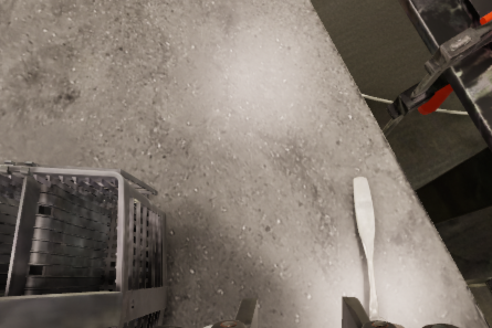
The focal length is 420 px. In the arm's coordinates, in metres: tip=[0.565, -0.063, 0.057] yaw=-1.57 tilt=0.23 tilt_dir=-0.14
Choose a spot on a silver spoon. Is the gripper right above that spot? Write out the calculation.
Silver spoon: at (364, 218)
Spot straight below the gripper: (287, 300)
Offset right in the picture ≈ 0.063 m
Offset up in the picture ≈ 0.066 m
Picture right, in the arm's axes = (cos(yaw), sin(yaw)) = (cos(-1.57), sin(-1.57)) = (0.001, -1.000)
Picture up, in the arm's axes = (-sin(yaw), cos(yaw)) = (1.000, 0.001)
Move = offset right × picture right + offset up × picture up = 0.063 × (0.001, -1.000) + 0.066 × (1.000, 0.001) = (0.066, -0.063) m
New position = tip + move = (0.565, -0.063) + (0.066, -0.063) = (0.631, -0.126) m
Distance to move = √(0.066² + (-0.063)²) = 0.091 m
Lined up (within 0.02 m)? 0.091 ≥ 0.02, so no
